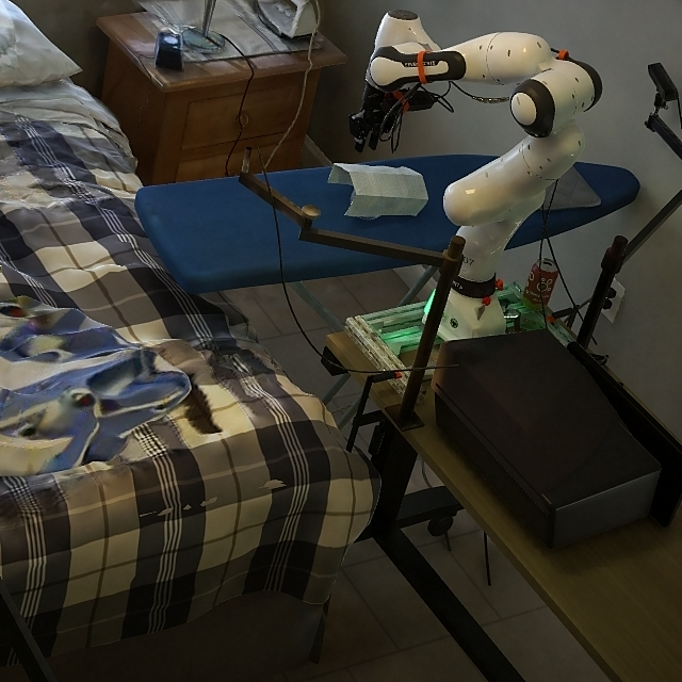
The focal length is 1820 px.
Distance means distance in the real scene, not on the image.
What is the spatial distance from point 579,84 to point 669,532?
0.960 m

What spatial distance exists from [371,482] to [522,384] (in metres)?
0.473

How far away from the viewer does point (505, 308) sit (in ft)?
13.658

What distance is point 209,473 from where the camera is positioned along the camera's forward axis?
12.487 feet

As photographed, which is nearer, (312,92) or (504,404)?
(504,404)

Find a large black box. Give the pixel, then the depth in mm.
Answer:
(562, 404), 3796 mm

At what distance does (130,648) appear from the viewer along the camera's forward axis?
13.073ft

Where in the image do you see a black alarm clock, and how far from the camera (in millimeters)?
(174, 43), 5127 millimeters

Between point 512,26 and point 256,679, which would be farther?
point 512,26

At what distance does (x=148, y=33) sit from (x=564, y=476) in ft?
7.381

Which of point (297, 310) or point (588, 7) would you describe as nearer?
point (588, 7)

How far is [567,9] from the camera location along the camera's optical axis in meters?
4.883

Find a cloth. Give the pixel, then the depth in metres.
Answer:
(369, 198), 4.243 metres

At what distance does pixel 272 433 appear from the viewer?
12.880ft

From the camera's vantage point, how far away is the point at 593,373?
3.925m

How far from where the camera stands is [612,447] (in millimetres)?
3770

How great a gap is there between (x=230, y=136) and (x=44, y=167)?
102.9cm

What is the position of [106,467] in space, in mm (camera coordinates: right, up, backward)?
(-481, -258, -3717)

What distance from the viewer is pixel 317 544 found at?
4001mm

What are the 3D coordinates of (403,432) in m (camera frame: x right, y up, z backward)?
(0.135, -0.197, -3.931)
